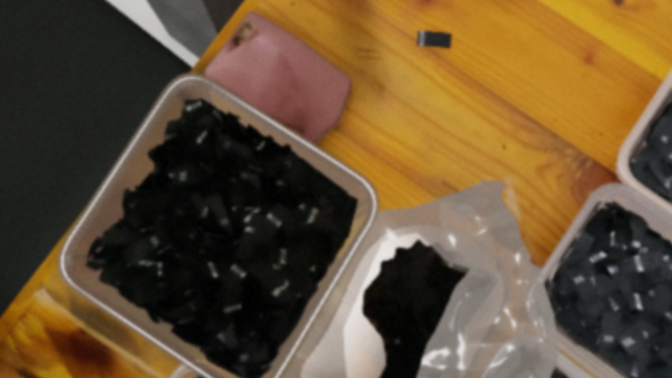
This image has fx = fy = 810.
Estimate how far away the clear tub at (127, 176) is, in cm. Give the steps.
Physical size ~ 16.7 cm
Opposite edges: (151, 342), (290, 128)
Size in pixels = sqrt((290 - 151)**2 + (342 - 128)**2) = 255 px
Depth = focal length * physical size / size in pixels = 810 * 16.7 / 255 = 53.0 cm
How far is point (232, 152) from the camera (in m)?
0.578
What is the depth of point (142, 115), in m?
0.842
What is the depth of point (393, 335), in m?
0.578
